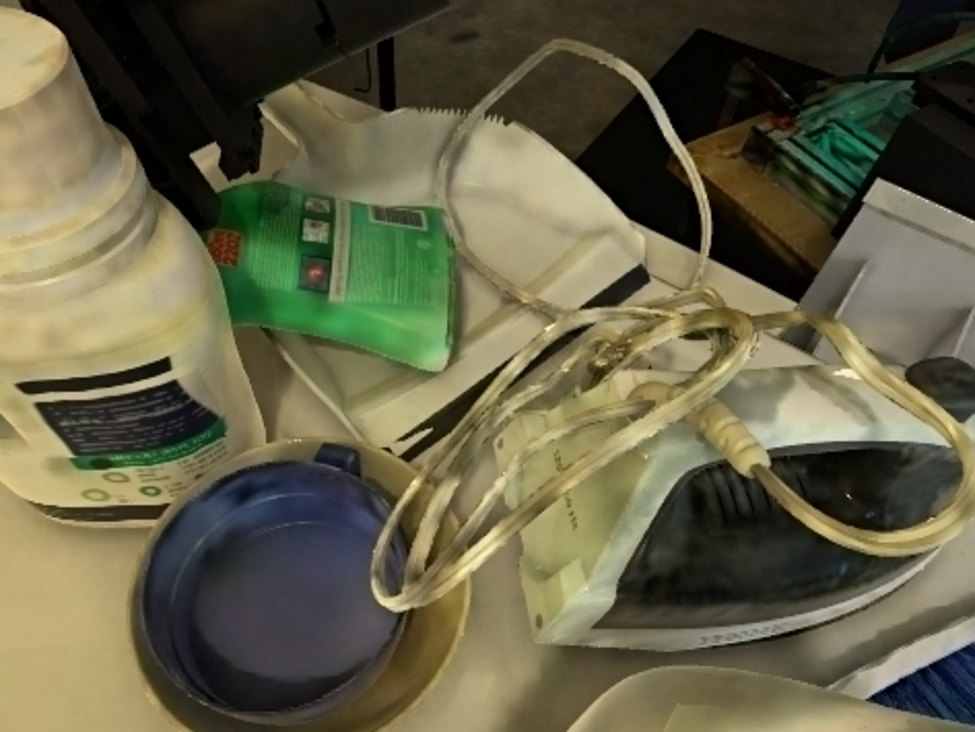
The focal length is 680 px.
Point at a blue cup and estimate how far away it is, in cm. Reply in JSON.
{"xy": [215, 590], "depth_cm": 31.4}
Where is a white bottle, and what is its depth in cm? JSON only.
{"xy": [81, 452], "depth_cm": 28.4}
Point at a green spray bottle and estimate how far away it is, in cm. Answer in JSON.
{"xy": [359, 275], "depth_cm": 36.7}
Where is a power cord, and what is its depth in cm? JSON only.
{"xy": [699, 291], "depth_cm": 29.2}
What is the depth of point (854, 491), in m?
0.302
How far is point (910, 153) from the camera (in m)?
0.608
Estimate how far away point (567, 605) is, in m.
0.270
